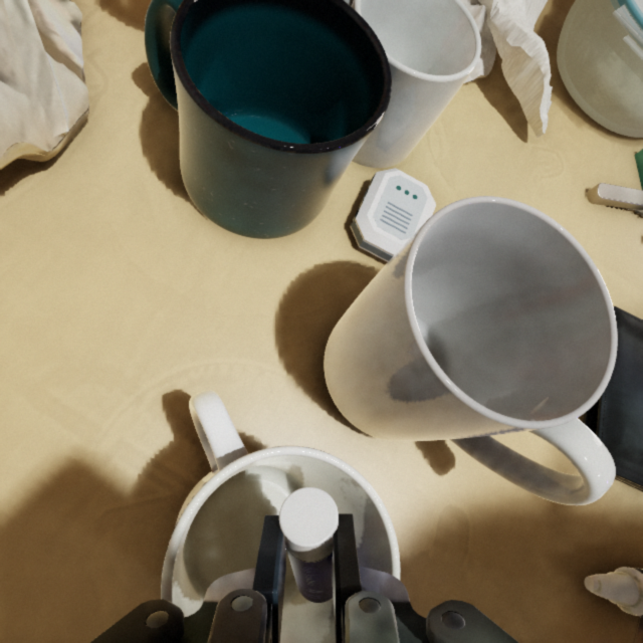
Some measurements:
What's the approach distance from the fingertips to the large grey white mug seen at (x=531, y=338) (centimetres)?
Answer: 7.0 centimetres from the fingertips.
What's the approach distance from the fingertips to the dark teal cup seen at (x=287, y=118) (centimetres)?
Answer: 17.4 centimetres from the fingertips.
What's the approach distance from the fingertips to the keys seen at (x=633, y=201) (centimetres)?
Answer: 23.5 centimetres from the fingertips.
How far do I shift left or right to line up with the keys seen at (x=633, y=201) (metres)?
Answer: 0.252 metres right.
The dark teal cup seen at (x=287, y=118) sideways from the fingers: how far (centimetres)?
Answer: Approximately 1.8 centimetres left.
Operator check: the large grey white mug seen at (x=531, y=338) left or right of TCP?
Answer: Right.
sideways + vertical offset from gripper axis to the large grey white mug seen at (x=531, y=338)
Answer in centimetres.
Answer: Go 10.2 centimetres right and 5.8 centimetres up.
